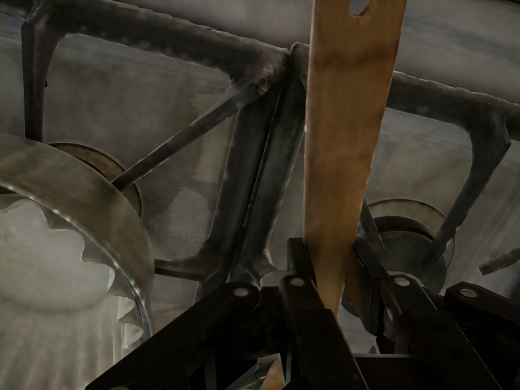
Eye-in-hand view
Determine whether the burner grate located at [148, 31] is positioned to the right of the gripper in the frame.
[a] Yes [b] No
b

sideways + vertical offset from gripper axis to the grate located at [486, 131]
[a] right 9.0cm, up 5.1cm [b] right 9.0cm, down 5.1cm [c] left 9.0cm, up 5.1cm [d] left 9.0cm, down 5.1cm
a

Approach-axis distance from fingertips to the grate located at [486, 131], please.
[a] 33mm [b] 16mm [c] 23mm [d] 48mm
d

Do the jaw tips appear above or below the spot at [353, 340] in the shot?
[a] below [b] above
b

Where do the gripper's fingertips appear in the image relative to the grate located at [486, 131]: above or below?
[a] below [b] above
a

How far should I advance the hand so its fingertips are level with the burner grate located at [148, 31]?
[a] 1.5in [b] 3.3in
a

